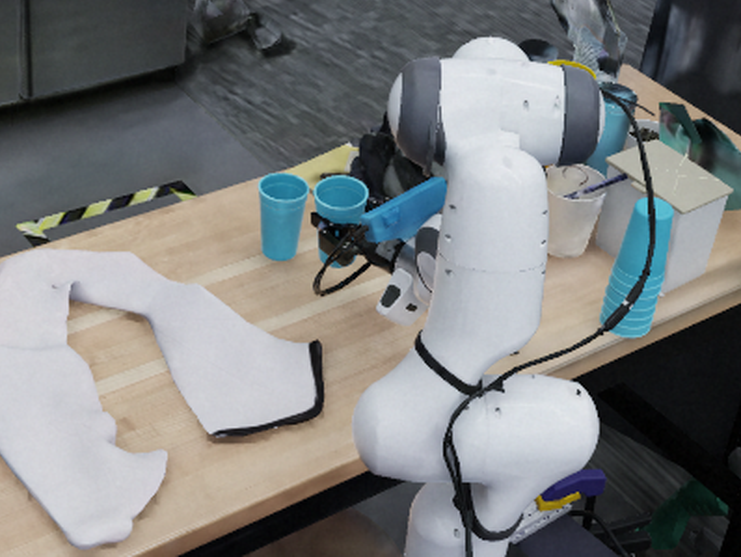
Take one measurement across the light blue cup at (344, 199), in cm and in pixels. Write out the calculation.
Actual size ≈ 7.2 cm
Opposite edges: (315, 197), (366, 201)
Size in pixels = sqrt((366 - 315)^2 + (201 - 197)^2) = 51 px
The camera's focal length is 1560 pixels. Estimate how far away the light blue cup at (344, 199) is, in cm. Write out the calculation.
Distance from the camera = focal length * actual size / size in pixels = 1560 * 7.2 / 51 = 220.2 cm
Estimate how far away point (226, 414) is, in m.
2.017
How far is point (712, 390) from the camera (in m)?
3.324
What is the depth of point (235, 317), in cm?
211.4
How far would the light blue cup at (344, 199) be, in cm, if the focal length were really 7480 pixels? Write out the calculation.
Distance from the camera = focal length * actual size / size in pixels = 7480 * 7.2 / 51 = 1056.0 cm
